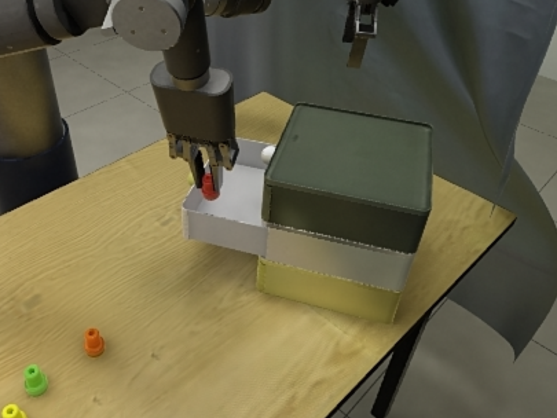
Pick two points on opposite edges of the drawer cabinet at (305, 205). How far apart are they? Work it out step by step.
Actual size ≈ 29.0 cm
Endpoints: (282, 298), (331, 107)
Size in the image = √((331 - 282)² + (298 - 107)²) = 197 px
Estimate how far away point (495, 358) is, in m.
1.53
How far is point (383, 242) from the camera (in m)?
0.65
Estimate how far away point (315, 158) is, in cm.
68.8
